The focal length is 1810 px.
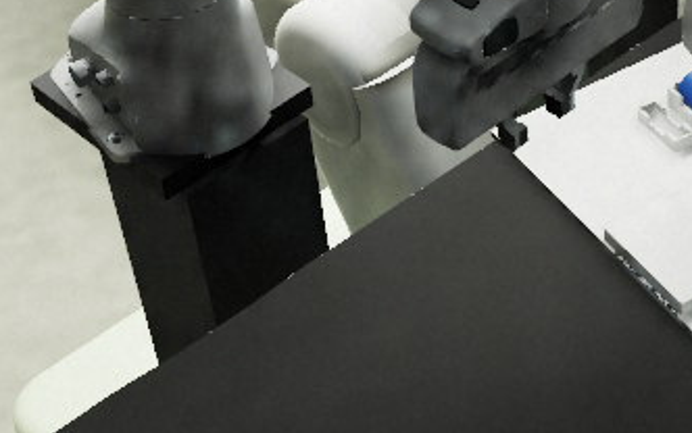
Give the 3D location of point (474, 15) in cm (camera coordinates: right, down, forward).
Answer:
(8.6, -13.5, 122.2)

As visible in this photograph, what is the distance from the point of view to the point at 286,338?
143.5 centimetres

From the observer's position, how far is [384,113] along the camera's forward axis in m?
1.690

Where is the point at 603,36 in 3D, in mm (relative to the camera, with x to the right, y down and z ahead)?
(188, -132, 1330)

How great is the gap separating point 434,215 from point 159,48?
0.269 meters

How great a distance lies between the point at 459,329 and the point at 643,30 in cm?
62.8

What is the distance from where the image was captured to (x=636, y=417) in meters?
1.338

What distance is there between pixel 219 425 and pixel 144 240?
0.373m

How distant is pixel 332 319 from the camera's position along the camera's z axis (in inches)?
56.87

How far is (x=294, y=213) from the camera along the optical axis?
168.3 centimetres

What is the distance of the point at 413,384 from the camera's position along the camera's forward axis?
1.386m

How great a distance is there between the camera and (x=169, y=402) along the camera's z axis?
1.399 m

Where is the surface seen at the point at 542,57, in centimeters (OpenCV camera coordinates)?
(14.0, -11.3, 129.1)

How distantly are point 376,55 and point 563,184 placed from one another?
263mm

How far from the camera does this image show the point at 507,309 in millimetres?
1432

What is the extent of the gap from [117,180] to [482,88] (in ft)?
1.702

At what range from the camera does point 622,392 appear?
135.7 cm
